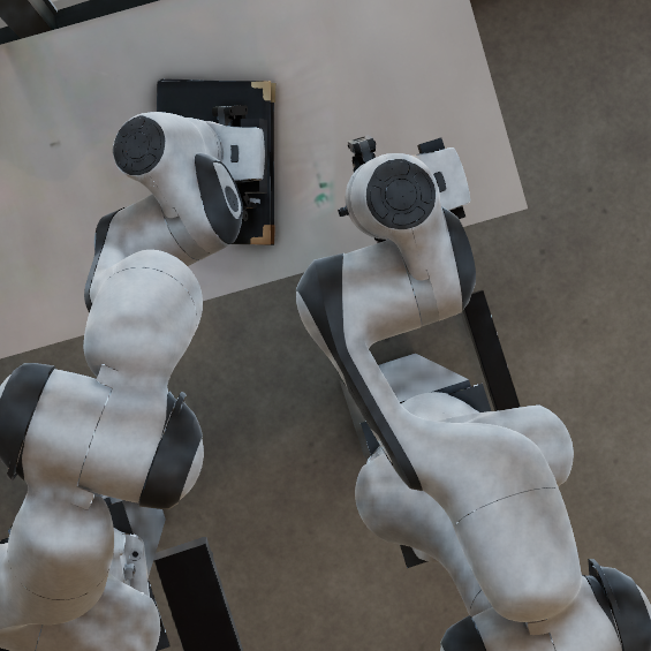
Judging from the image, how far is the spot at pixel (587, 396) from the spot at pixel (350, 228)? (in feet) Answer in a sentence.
A string stretched from the spot at pixel (587, 396) to the spot at pixel (350, 228) would measure 3.0 ft.
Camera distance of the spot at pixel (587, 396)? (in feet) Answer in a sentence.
The scene depth at the spot at pixel (587, 396) is 10.8 ft.
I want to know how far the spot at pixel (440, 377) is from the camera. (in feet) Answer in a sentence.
The spot at pixel (440, 377) sits 8.7 ft from the camera.
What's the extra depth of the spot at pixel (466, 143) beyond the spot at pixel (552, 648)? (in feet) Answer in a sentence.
Depth-wise, the spot at pixel (466, 143) exceeds the spot at pixel (552, 648) by 2.3 ft.
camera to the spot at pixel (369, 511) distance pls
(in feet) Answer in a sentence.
From the viewpoint of this photo, the spot at pixel (369, 511) is 7.0 ft away.
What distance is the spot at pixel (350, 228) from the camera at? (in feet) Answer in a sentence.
The estimated depth of the spot at pixel (350, 228) from the camera is 8.3 ft.
